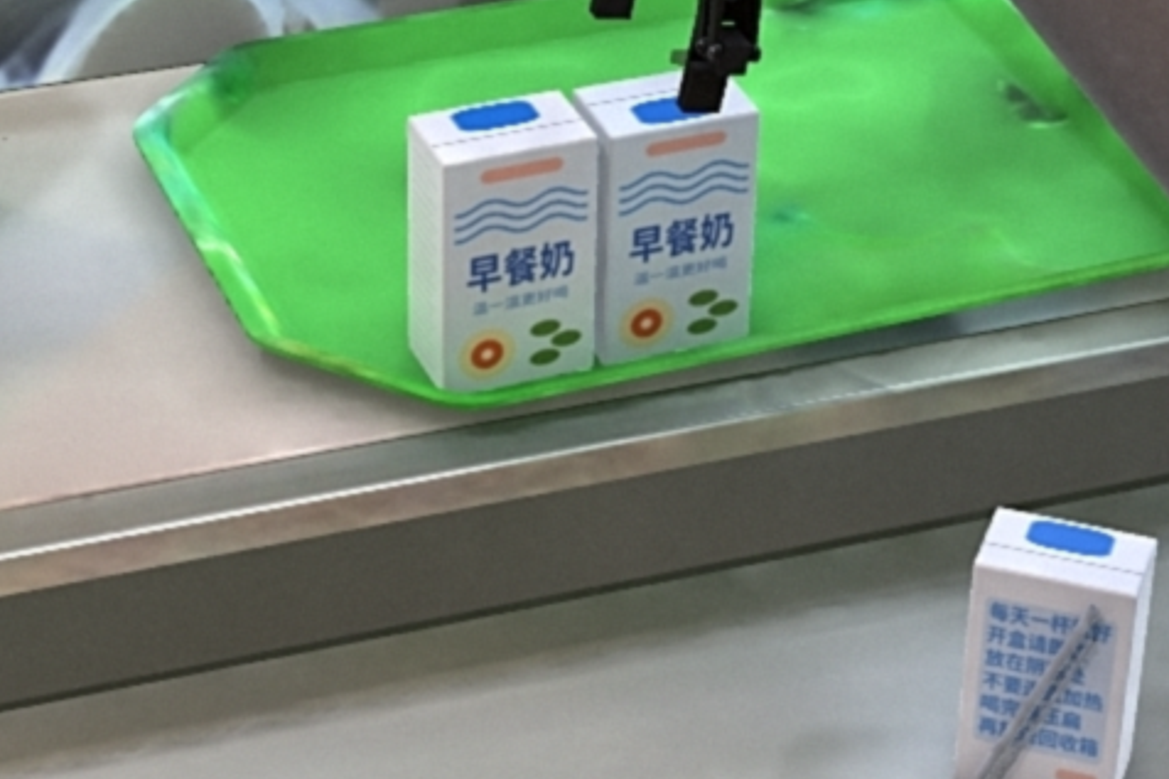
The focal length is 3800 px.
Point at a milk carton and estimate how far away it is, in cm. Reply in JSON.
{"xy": [497, 224], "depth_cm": 142.2}
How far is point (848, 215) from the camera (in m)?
1.583
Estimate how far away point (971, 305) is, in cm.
150.5
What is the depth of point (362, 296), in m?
1.510
